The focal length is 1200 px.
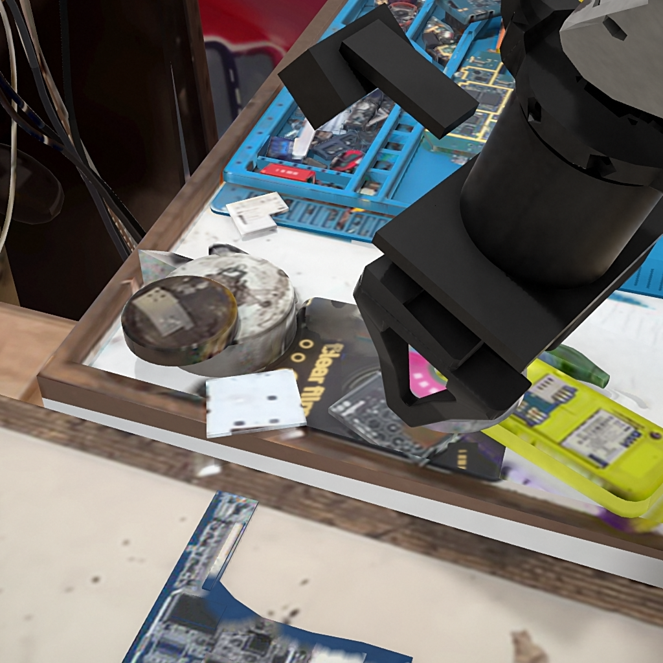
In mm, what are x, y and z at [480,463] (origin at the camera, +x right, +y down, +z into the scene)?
(64, 56, 512)

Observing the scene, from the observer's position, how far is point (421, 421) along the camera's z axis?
1.511 feet

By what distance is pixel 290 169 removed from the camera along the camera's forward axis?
66.1 centimetres

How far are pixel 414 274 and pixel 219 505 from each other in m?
0.157

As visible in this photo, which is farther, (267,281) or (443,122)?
(267,281)

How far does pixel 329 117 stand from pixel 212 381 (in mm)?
161

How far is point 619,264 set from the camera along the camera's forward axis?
40.9cm

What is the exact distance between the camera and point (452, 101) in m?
0.411

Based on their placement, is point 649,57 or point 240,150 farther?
point 240,150

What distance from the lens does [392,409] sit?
473 mm

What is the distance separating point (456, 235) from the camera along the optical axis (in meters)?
0.397

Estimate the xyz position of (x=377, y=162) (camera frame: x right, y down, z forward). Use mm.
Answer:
(26, -95, 677)

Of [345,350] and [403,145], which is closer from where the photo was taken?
[345,350]

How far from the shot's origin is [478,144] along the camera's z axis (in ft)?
2.240

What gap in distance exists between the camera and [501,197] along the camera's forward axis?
377mm

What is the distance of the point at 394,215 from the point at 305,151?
0.068 metres

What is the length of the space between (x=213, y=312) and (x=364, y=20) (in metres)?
0.167
